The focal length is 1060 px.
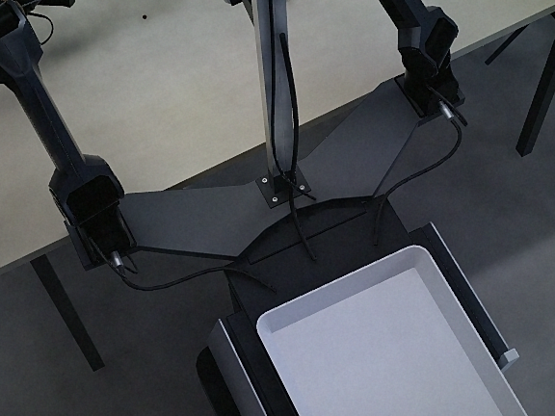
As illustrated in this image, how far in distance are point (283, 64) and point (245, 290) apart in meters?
0.43

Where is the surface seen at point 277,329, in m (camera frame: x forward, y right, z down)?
(1.670, -0.001, 0.192)

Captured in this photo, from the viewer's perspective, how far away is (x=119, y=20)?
196.8 centimetres

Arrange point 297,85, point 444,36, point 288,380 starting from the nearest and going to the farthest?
point 288,380, point 444,36, point 297,85

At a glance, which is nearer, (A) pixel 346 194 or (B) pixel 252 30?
(A) pixel 346 194

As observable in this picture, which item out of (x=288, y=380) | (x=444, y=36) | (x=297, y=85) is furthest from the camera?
(x=297, y=85)

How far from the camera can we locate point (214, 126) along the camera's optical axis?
73.25 inches

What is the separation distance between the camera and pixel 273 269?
1.72 m

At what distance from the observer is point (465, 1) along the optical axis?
77.49 inches

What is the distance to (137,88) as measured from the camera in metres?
1.90

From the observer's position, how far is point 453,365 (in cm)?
163.4

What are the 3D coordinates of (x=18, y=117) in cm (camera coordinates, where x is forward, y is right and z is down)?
(187.9, -46.1, -16.2)

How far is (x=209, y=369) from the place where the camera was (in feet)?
7.60

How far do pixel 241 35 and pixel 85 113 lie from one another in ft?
1.05

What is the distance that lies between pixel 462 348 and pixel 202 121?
59.9 centimetres

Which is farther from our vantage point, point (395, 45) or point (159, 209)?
point (395, 45)

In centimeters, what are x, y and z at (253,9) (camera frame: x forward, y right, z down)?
(132.6, -3.0, -24.9)

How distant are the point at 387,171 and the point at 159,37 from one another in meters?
0.51

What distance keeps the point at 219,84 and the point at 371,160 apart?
12.67 inches

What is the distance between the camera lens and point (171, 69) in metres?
1.92

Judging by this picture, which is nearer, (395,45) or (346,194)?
(346,194)

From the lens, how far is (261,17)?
4.356ft

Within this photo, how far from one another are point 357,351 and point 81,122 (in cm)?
64.3
